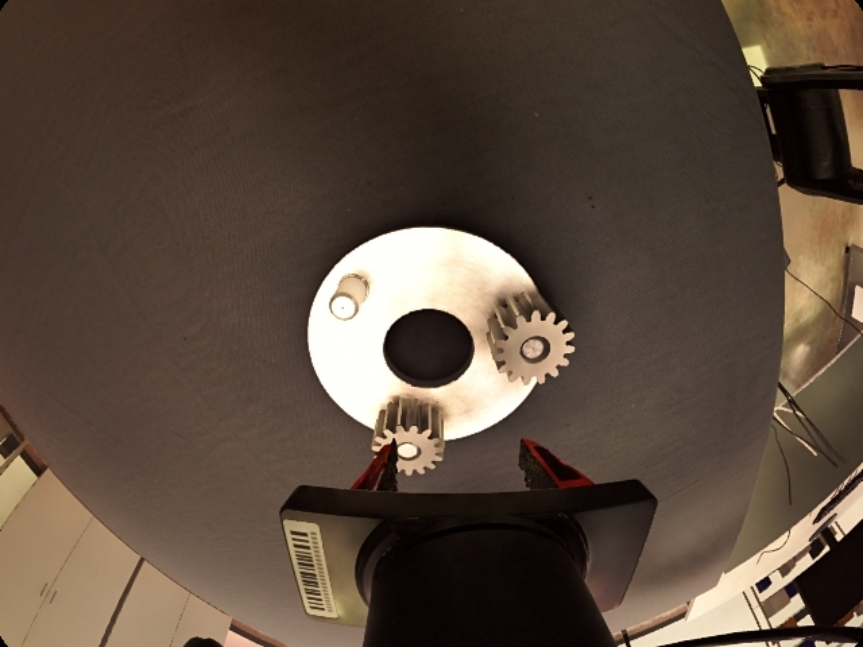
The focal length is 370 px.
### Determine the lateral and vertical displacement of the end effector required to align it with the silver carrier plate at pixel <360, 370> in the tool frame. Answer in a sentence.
To center the silver carrier plate at pixel <360, 370> on the tool axis, the gripper moves 0.055 meters left and 0.030 meters up.

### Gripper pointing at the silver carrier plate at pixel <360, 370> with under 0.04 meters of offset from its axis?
no

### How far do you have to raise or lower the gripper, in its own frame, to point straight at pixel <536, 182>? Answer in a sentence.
In the gripper frame, the vertical correction needed to align with pixel <536, 182> is 0.131 meters up.

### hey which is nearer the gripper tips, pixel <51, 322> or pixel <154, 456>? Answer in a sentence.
Of pixel <51, 322> and pixel <154, 456>, the fingers are closer to pixel <154, 456>.

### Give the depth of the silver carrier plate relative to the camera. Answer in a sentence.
The silver carrier plate is at a depth of 0.209 meters.

